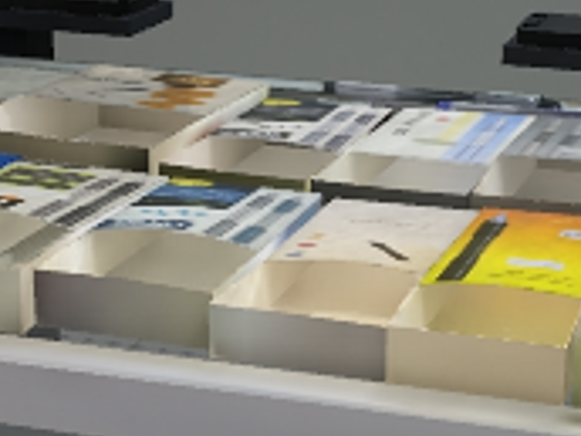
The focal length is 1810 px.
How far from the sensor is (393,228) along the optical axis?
725 mm

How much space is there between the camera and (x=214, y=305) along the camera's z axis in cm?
63.5

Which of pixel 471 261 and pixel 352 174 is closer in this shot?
pixel 471 261

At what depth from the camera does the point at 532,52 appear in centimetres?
113.9

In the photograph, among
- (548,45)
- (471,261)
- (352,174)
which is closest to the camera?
(471,261)

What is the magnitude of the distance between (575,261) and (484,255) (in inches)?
1.35

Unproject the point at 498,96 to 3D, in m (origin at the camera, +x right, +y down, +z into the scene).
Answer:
(0.117, -0.068, 1.026)

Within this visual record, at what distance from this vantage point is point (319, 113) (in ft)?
2.970

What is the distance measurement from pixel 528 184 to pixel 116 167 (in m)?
0.205

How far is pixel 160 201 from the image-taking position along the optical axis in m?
0.751

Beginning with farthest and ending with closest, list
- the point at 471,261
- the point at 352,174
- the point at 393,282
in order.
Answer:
the point at 352,174 → the point at 393,282 → the point at 471,261

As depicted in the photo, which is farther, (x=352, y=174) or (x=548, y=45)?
(x=548, y=45)

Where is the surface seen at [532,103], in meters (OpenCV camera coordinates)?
(0.135, -0.064, 1.018)

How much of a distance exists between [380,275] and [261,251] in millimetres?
65

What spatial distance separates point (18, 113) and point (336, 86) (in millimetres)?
235

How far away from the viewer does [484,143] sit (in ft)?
2.793

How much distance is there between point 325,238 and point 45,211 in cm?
11.2

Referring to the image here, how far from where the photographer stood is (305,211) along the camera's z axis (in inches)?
29.48

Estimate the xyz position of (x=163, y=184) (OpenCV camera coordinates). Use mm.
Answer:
(-55, -15, 781)

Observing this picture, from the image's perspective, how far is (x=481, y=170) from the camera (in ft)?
2.953

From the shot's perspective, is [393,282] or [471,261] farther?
[393,282]

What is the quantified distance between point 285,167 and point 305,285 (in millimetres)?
187

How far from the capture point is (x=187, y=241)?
776 millimetres
